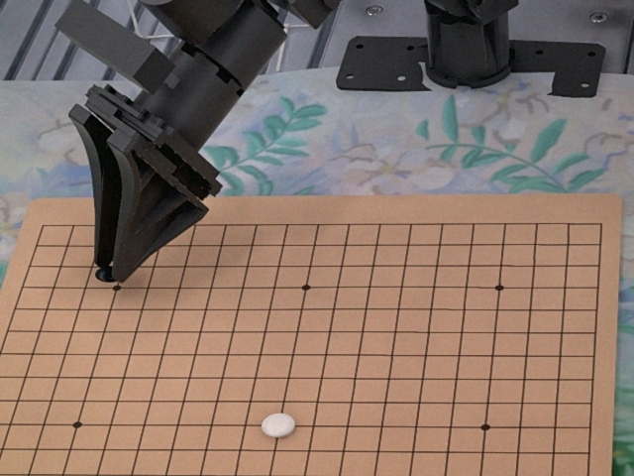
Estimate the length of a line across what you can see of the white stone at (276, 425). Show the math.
Actual span ≈ 2.2 cm
Opposite edges: (261, 425), (294, 425)
Span in the image = 294 − 261 = 33 px
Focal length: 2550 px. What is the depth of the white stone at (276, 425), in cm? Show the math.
Distance from the camera = focal length × actual span ÷ span in the image = 2550 × 2.2 ÷ 33 = 170.0 cm
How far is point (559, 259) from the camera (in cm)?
177.4
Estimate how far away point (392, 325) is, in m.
1.737
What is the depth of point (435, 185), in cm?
185.7
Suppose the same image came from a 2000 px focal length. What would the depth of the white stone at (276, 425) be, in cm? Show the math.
Distance from the camera = focal length × actual span ÷ span in the image = 2000 × 2.2 ÷ 33 = 133.3 cm
